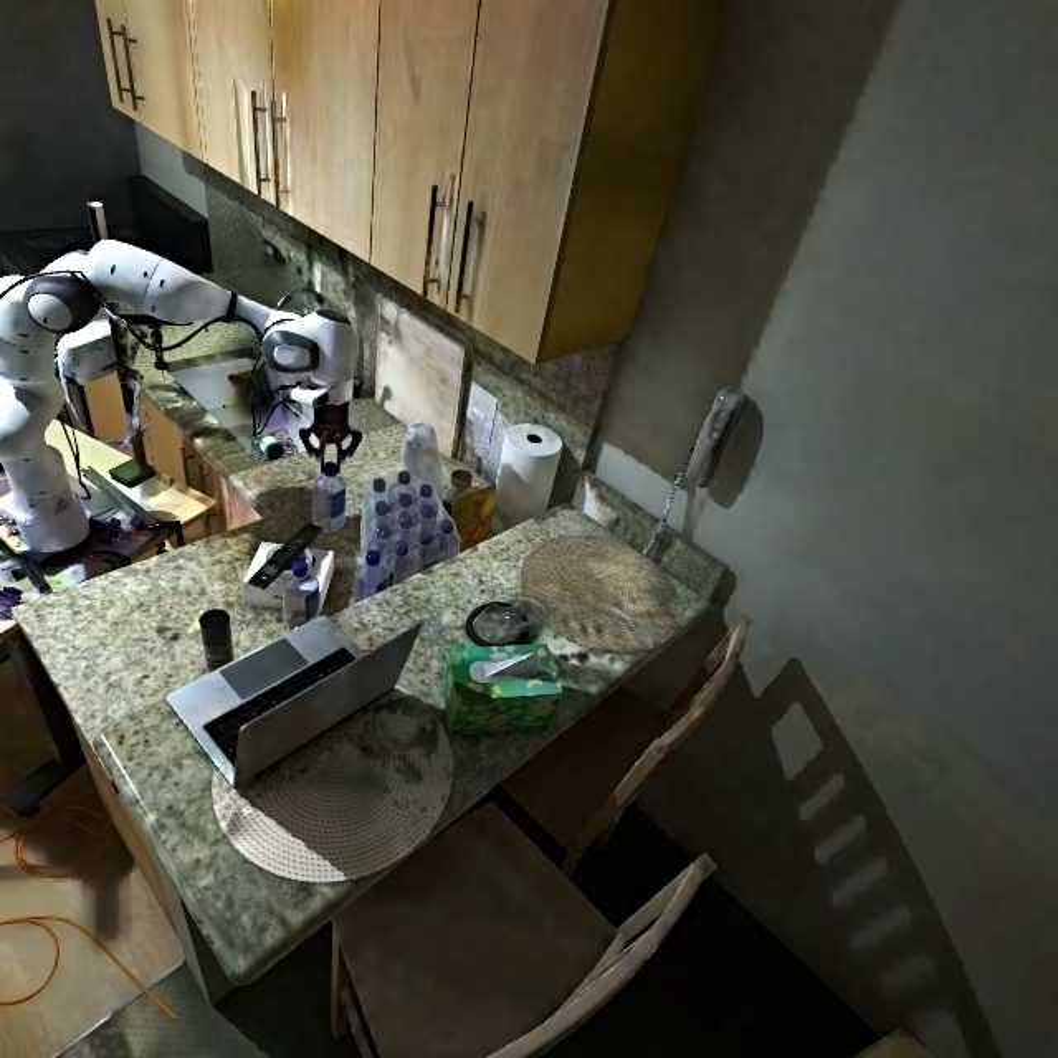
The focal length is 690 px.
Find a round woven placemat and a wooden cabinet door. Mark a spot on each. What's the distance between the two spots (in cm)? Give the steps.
Round woven placemat: at (594, 594), depth ≈ 156.6 cm
Wooden cabinet door: at (539, 152), depth ≈ 117.7 cm
Offset across the image ≈ 80.3 cm
Depth offset = 156.6 - 117.7 = 38.9 cm
Total distance = √(offset across the image² + depth offset²) = √(80.3² + 38.9²) = 89.2 cm
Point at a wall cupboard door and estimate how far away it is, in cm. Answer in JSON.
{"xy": [166, 100], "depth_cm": 201.9}
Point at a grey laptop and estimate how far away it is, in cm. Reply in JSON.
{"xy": [275, 723], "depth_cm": 97.5}
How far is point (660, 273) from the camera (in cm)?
144.9
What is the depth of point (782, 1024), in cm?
184.6
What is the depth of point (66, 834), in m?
1.878
